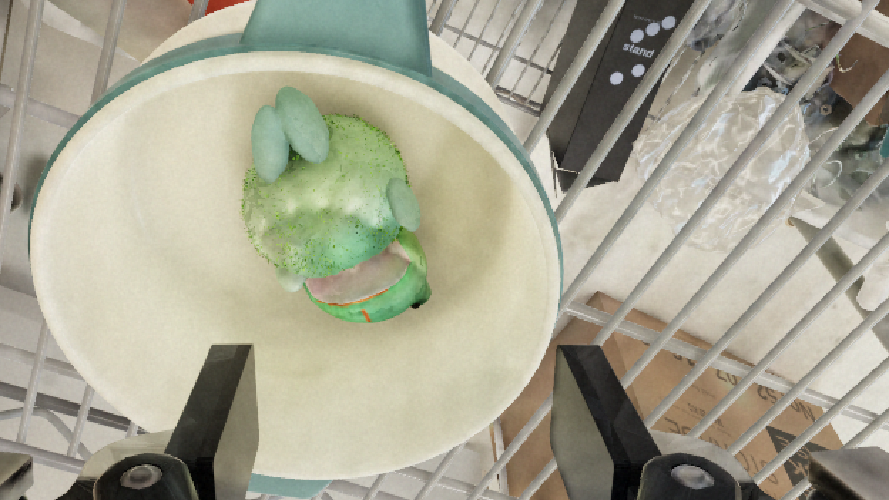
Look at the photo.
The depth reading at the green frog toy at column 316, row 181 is 20.1 cm.
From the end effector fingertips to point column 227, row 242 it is 11.4 cm.
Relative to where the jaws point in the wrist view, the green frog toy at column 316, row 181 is 2.2 cm up.
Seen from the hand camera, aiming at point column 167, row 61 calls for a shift up.
